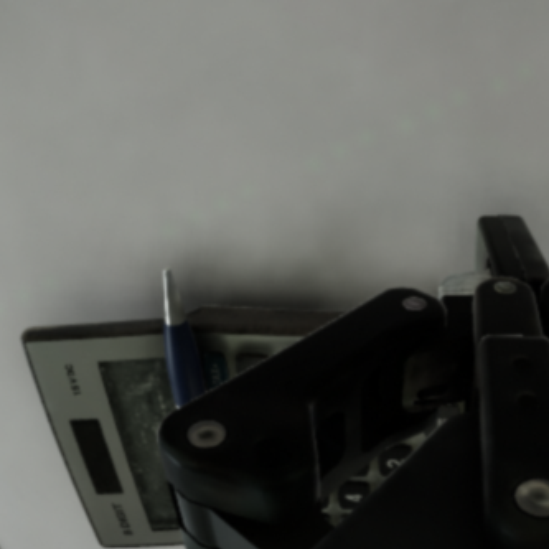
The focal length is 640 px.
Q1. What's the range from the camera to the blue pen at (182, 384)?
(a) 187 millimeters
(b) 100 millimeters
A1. a

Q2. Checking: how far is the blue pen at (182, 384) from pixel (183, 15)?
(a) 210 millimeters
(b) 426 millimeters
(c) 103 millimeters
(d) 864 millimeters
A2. c

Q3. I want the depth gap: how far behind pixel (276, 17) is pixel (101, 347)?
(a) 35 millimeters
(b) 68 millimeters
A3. a

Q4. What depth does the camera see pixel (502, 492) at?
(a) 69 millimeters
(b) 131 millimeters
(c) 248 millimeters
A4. a

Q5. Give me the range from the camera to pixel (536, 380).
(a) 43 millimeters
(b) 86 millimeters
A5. b

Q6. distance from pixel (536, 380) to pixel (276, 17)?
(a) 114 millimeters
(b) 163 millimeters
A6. a

